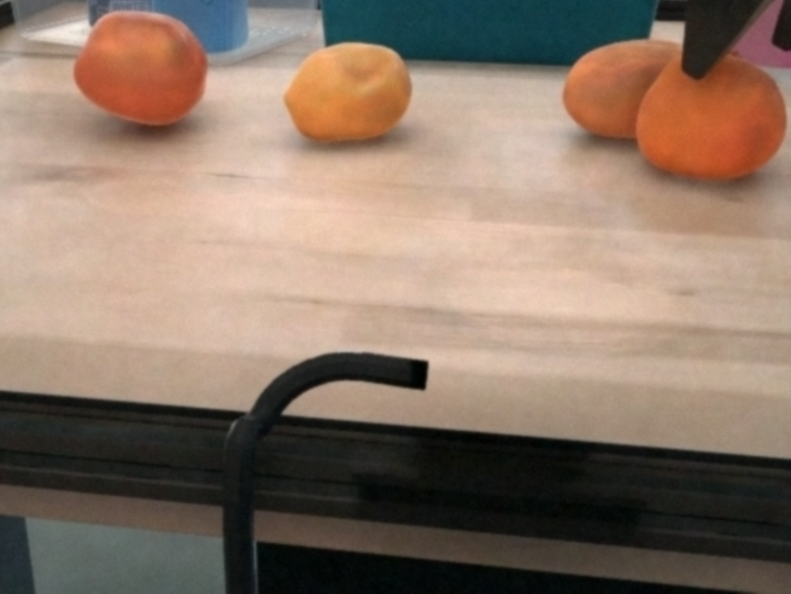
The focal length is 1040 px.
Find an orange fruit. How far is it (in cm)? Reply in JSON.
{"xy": [719, 114], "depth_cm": 51.0}
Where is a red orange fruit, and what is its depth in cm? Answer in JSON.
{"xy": [141, 51], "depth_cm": 57.1}
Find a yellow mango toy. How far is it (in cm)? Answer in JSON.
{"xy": [330, 91], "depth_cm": 56.1}
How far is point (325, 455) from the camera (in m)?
0.290
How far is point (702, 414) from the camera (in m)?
0.328
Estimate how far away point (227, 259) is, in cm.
43.7
